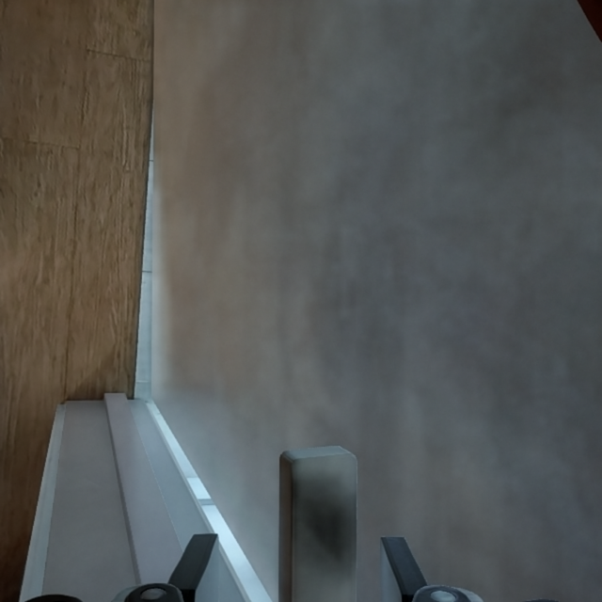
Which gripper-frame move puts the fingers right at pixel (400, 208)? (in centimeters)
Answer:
right: 4.1 cm; up: 11.8 cm; forward: 6.7 cm
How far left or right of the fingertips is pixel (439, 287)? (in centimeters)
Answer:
right: 5.1 cm
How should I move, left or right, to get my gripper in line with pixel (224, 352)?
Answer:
left
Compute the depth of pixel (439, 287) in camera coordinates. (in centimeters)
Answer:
21.4 cm
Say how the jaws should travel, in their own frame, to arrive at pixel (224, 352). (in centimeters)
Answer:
left: 6.9 cm; up: 4.7 cm; forward: 36.3 cm
